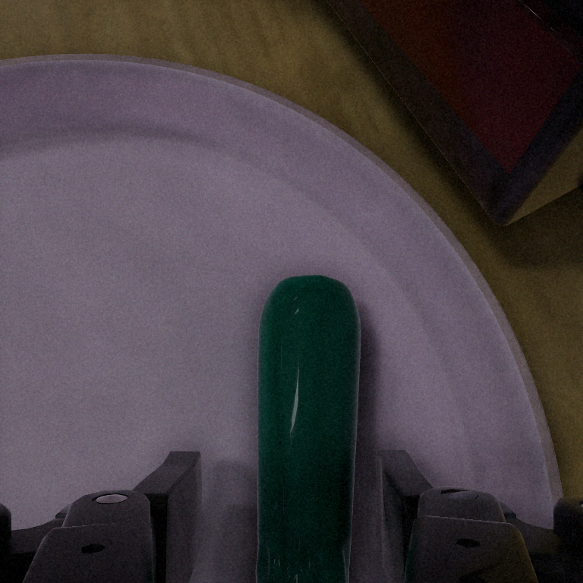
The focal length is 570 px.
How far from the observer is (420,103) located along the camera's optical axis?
0.147 m

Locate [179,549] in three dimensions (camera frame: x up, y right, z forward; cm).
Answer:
(-4.7, -2.0, 10.4)

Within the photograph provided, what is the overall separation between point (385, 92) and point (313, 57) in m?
0.028

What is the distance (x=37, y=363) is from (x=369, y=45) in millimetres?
127

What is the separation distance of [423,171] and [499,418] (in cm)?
8.0

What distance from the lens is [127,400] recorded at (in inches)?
6.03

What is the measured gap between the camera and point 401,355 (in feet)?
0.510

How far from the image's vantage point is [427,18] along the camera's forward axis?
0.416 ft

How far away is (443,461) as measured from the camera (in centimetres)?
14.6

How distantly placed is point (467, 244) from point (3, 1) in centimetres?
18.6

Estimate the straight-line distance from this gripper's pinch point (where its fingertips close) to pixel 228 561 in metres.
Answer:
0.025

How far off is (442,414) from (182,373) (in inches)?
2.79

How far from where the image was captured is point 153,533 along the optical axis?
0.301ft

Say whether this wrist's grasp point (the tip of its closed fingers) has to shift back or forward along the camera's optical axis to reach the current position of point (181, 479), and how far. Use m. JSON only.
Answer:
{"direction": "back", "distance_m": 0.026}

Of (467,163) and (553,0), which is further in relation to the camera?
(467,163)

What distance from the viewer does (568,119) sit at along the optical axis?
0.339 ft

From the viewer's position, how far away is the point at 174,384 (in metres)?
0.154

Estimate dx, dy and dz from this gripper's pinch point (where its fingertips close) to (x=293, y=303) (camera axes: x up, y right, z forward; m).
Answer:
(0.045, 0.001, 0.003)

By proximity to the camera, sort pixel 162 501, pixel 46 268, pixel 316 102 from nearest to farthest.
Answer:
pixel 162 501 → pixel 46 268 → pixel 316 102

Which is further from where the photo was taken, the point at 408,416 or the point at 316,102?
the point at 316,102

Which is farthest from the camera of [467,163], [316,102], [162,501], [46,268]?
[316,102]

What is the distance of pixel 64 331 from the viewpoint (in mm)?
160

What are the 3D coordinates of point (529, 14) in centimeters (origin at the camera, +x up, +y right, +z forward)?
(4.9, 4.2, 10.0)

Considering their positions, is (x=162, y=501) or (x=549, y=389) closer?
(x=162, y=501)

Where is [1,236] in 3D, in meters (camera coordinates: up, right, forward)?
(0.017, -0.087, 0.171)

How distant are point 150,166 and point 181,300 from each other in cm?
4.6

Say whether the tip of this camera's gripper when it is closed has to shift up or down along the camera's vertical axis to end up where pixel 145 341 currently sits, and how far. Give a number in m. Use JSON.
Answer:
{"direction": "up", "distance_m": 0.034}
